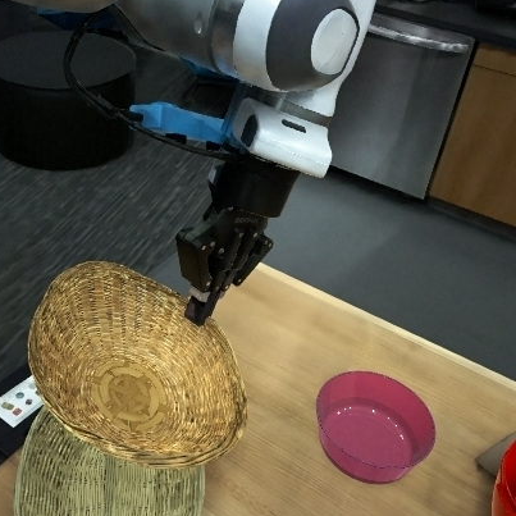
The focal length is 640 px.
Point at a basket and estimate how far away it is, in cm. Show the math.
Pixel: (131, 396)
Endpoints: (33, 318), (246, 425)
Size in the image = √((246 − 33)² + (425 − 318)²) = 238 px
Actual size ≈ 21.0 cm
Depth = focal length × actual size ÷ size in the image = 640 × 21.0 ÷ 238 = 56.5 cm
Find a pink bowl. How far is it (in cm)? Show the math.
Pixel: (379, 411)
Endpoints: (318, 427), (435, 427)
Size in the image = 435 − 318 = 117 px
Actual size ≈ 11.9 cm
Depth = focal length × actual size ÷ size in the image = 640 × 11.9 ÷ 117 = 65.1 cm
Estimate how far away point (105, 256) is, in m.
2.480
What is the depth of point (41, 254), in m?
2.467
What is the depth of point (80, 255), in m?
2.476
